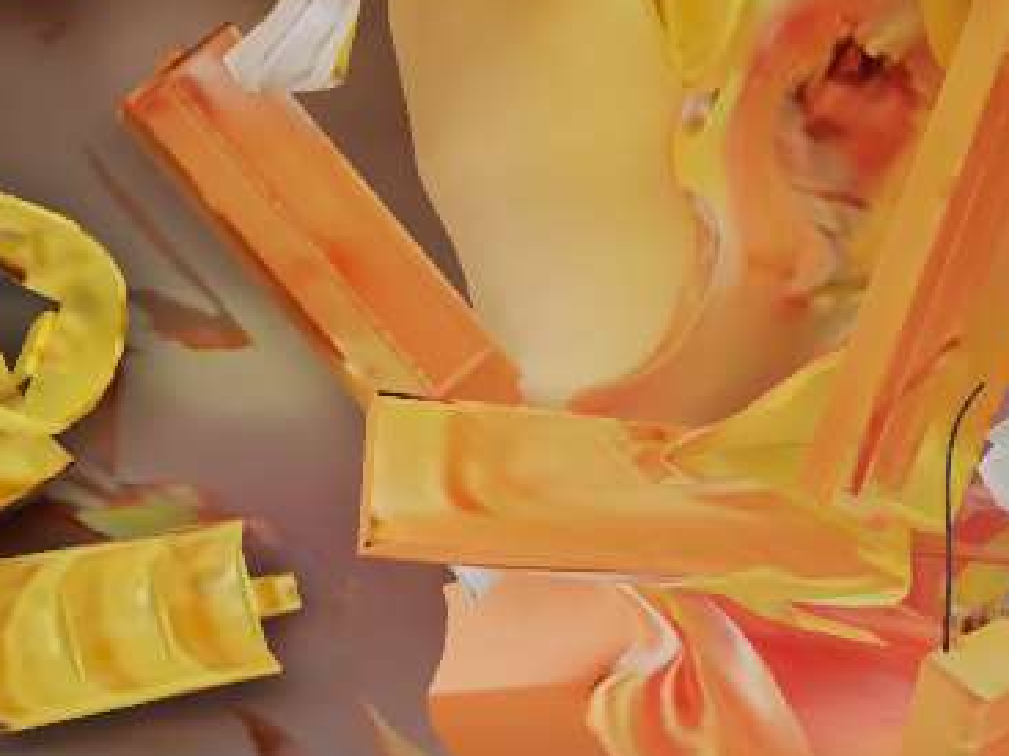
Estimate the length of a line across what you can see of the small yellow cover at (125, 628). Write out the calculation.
Real size ≈ 3.4 cm
Opposite edges: (106, 541), (142, 703)
Size in pixels = sqrt((142 - 106)^2 + (703 - 541)^2) = 166 px
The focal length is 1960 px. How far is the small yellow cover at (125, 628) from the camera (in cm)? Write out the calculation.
Distance = focal length * real size / size in pixels = 1960 * 3.4 / 166 = 40.1 cm
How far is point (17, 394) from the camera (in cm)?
40.9
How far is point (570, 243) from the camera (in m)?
0.426
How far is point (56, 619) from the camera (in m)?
0.399
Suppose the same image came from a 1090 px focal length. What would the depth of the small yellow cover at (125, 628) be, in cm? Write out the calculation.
Distance = focal length * real size / size in pixels = 1090 * 3.4 / 166 = 22.3 cm
